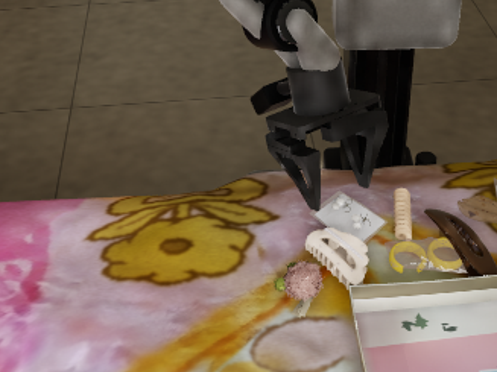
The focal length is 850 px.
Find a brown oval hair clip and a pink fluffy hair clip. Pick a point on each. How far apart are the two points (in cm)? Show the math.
Brown oval hair clip: pixel (481, 267), depth ≈ 80.0 cm
Pink fluffy hair clip: pixel (304, 287), depth ≈ 80.0 cm
Gap in the image plane ≈ 16.7 cm
Depth gap = 80.0 - 80.0 = 0.0 cm
Straight-line distance = sqrt(gap in the image plane^2 + depth gap^2) = sqrt(16.7^2 + 0.0^2) = 16.7 cm
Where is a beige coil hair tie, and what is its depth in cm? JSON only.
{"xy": [402, 202], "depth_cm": 88.4}
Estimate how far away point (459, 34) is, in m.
2.48
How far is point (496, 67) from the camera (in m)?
2.31
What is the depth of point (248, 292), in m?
0.82
